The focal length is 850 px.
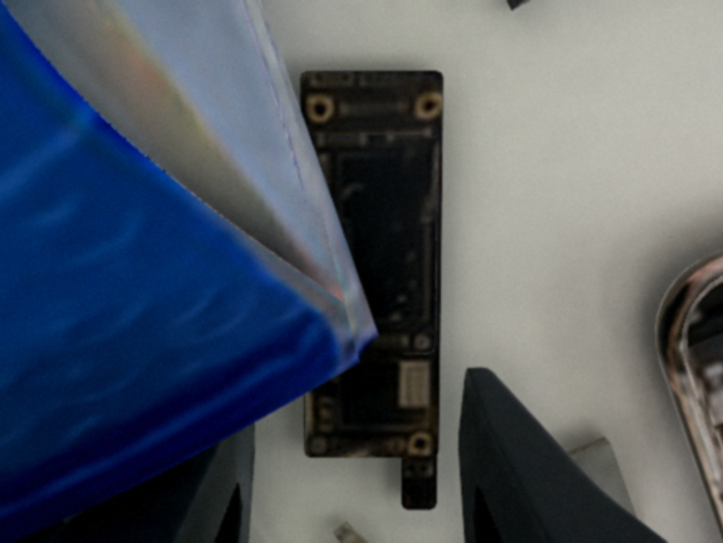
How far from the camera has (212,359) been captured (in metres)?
0.065

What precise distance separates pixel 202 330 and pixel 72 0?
30mm

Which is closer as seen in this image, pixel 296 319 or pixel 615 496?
pixel 296 319

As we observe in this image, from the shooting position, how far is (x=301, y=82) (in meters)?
0.118

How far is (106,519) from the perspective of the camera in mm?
71

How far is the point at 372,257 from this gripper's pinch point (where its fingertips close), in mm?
21

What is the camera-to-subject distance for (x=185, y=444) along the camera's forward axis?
0.229 ft

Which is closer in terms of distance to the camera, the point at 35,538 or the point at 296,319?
the point at 296,319

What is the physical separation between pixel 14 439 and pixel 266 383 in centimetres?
1.9

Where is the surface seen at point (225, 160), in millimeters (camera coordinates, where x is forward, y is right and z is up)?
(69, -11, 9)

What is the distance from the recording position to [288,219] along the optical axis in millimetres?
69

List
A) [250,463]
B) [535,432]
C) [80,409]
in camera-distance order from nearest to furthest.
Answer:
[80,409] < [535,432] < [250,463]

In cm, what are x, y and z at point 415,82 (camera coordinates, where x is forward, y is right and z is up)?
(11.8, 0.7, 2.6)

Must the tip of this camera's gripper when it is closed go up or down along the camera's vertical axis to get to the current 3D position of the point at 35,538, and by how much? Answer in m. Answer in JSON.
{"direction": "down", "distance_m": 0.022}

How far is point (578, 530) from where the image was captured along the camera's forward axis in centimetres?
7.0

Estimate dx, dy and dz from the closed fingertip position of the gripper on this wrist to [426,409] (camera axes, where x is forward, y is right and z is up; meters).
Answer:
(0.012, 0.010, -0.003)

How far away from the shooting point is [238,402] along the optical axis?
7.0cm

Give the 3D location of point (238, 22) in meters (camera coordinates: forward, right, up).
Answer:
(0.066, -0.010, 0.019)

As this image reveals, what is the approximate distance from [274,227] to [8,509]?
0.105ft

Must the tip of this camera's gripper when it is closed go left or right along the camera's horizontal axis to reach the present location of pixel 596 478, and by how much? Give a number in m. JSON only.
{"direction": "right", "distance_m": 0.035}

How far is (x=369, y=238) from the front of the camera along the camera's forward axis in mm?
120

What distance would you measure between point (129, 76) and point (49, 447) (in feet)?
0.099

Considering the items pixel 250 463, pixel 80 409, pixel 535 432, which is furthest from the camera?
pixel 250 463

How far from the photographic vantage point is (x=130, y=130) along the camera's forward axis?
7.1 cm

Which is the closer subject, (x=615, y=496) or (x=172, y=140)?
(x=172, y=140)

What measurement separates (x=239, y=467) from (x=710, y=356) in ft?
0.227

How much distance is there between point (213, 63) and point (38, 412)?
0.029 metres
